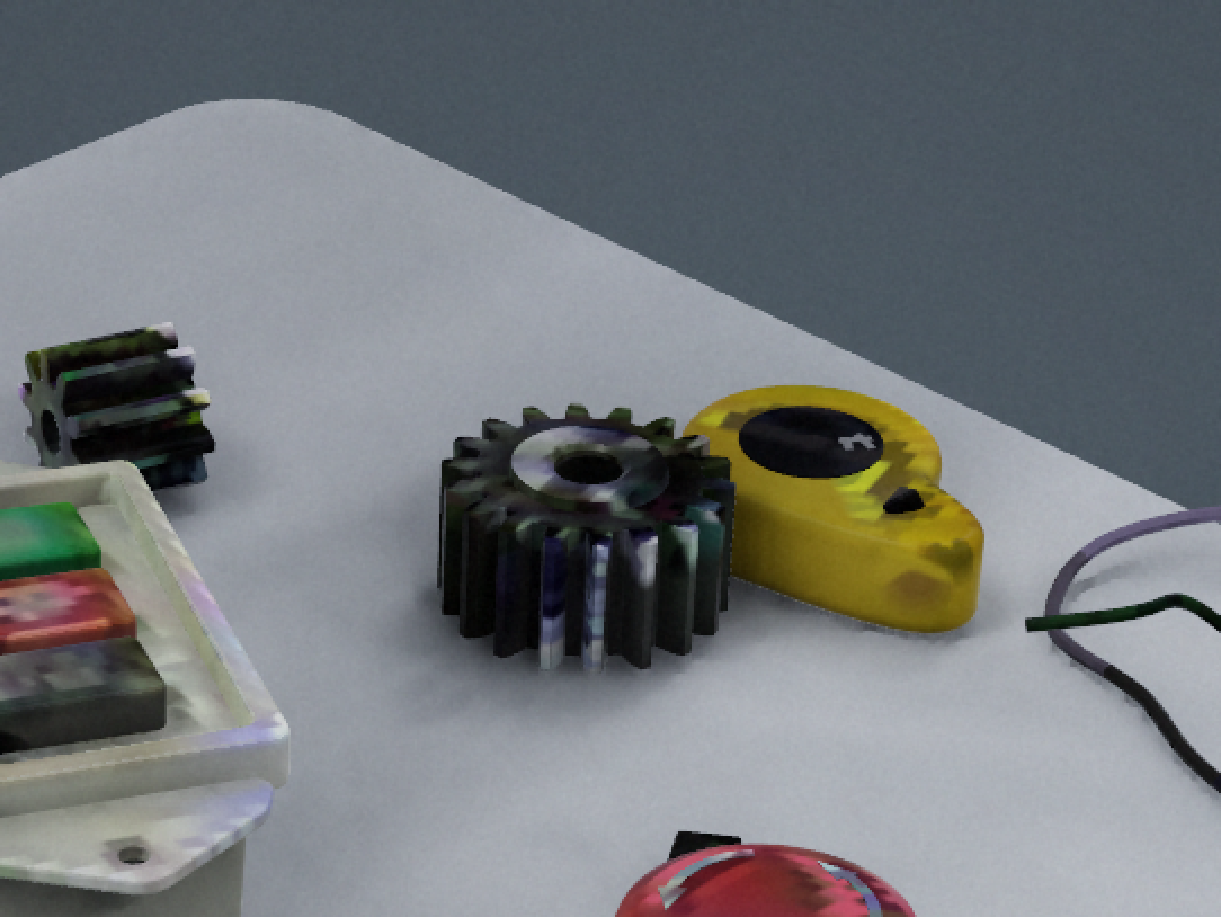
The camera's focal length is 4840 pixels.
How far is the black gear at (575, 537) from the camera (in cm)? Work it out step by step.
Actual size ≈ 5.0 cm
Edges: (439, 531), (731, 545)
Apparent size = √((731 - 439)² + (545 - 531)²) = 292 px
Distance = focal length · actual size / apparent size = 4840 · 5.0 / 292 = 82.9 cm
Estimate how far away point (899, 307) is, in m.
2.624
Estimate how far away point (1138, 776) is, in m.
0.800
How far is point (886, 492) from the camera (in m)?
0.839
